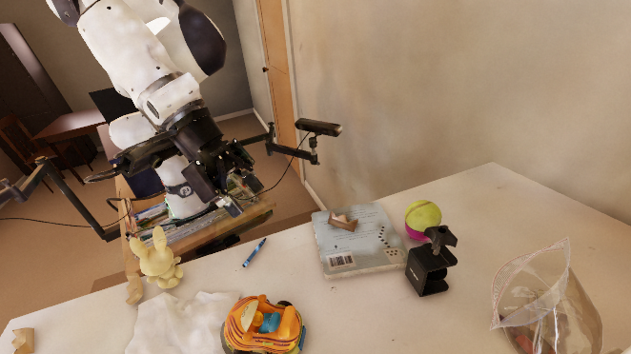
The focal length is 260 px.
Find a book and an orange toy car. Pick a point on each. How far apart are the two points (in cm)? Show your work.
Book: pixel (378, 247), depth ≈ 50.2 cm
Orange toy car: pixel (270, 324), depth ≈ 37.5 cm
Difference in the image plane ≈ 21.8 cm
Depth difference = 50.2 − 37.5 = 12.7 cm
Total distance = √(difference in the image plane² + depth difference²) = √(21.8² + 12.7²) = 25.2 cm
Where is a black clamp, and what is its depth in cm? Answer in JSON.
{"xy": [428, 265], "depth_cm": 39.2}
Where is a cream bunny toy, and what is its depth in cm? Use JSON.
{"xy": [156, 257], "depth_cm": 47.6}
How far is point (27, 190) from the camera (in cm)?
78.6
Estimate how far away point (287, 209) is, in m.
2.378
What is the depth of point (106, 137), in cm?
135.3
